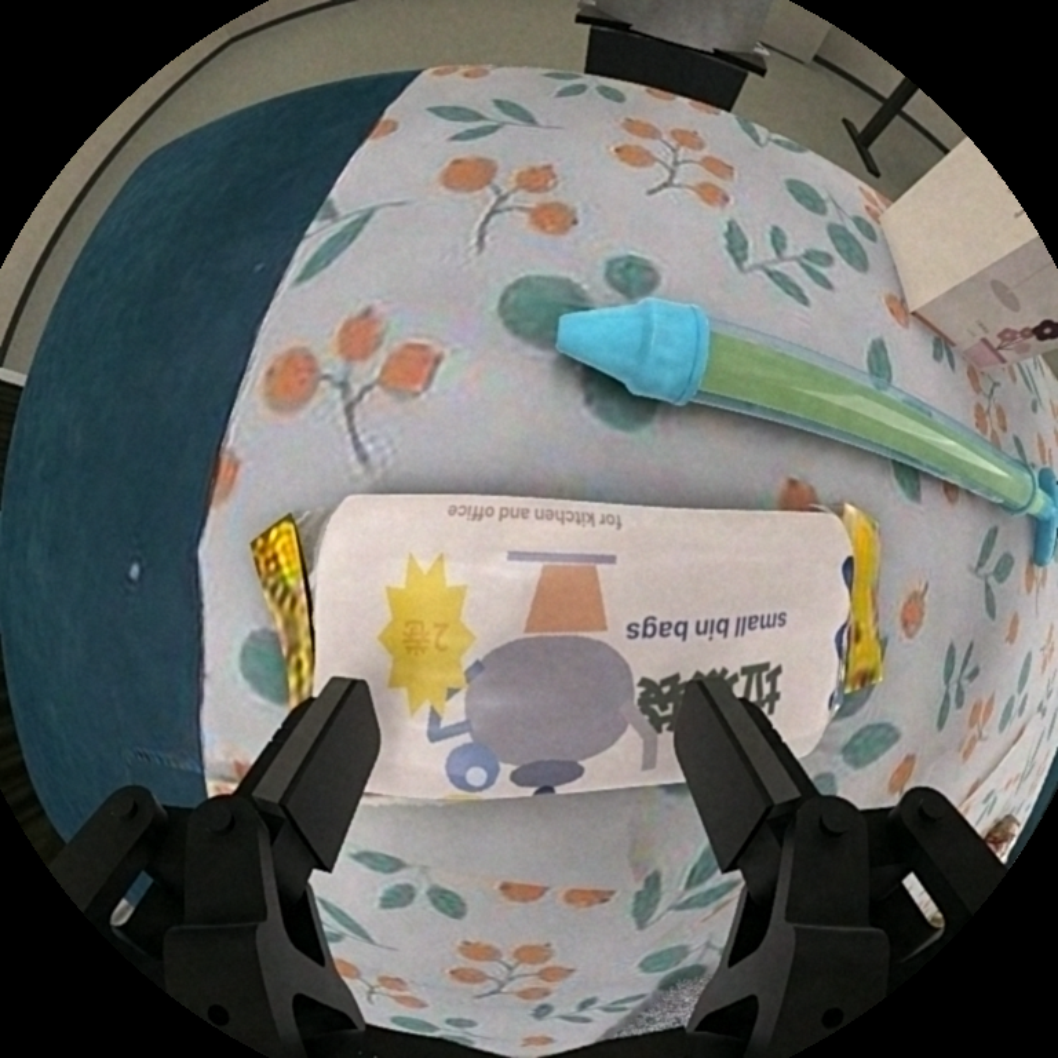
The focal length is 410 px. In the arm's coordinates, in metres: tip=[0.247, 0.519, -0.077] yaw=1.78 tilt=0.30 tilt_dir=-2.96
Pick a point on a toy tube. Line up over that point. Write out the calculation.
Toy tube: at (664, 369)
Where the gripper would land: (526, 687)
Gap right in the picture ≈ 0.039 m
Gap up in the picture ≈ 0.086 m
Picture right, in the arm's axes = (cos(yaw), sin(yaw)) = (cos(1.78), sin(1.78)) = (-0.208, 0.978)
Picture up, in the arm's axes = (-sin(yaw), cos(yaw)) = (-0.978, -0.208)
Move = gap right × picture right + gap up × picture up = 0.039 × (-0.208, 0.978) + 0.086 × (-0.978, -0.208) = (-0.092, 0.020) m
New position = tip + move = (0.247, 0.519) + (-0.092, 0.020) = (0.155, 0.539) m
Length of the move = √((-0.092)² + 0.020²) = 0.094 m
Lined up to begin with (within 0.02 m)? 0.094 ≥ 0.02, so no
